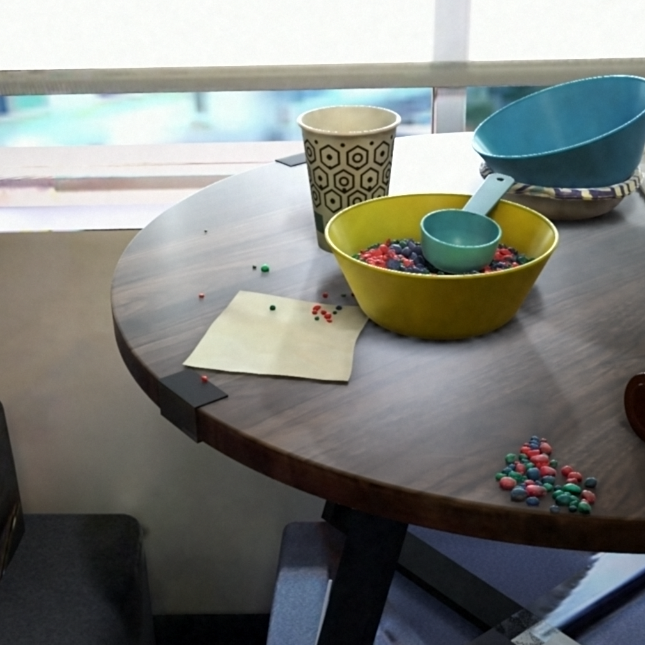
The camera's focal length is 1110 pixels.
[request] Say whether the teal measuring scoop seen at (x=468, y=241) is located less than 40 cm from the camera that shot this.
Options: Yes | No
[reply] No
[request] camera to the paper napkin seen at (x=268, y=351) distance pls
Options: 20.9 cm | 80.7 cm | 158.6 cm | 41.1 cm
[reply] 80.7 cm
[request] In this picture, how far from the camera is the blue bowl seen at (x=592, y=117)?
Options: 196.6 cm | 110.4 cm
[reply] 110.4 cm
[request] quick q: the spot at (x=4, y=321) farther from cam than the spot at (x=383, y=215)?
Options: Yes | No
[reply] Yes
[request] The teal measuring scoop seen at (x=468, y=241) from the blue bowl seen at (x=592, y=117), distance?
Options: 30.5 cm | 61.4 cm | 15.1 cm
[reply] 30.5 cm
[request] The yellow bowl seen at (x=353, y=230) and the spot at (x=201, y=470): which one is nearer to the camera?
Options: the spot at (x=201, y=470) | the yellow bowl seen at (x=353, y=230)
[reply] the yellow bowl seen at (x=353, y=230)
[request] In this picture, how far from the camera is the spot at (x=101, y=352)?
Options: 175.7 cm | 88.7 cm | 44.7 cm | 22.6 cm
[reply] 175.7 cm
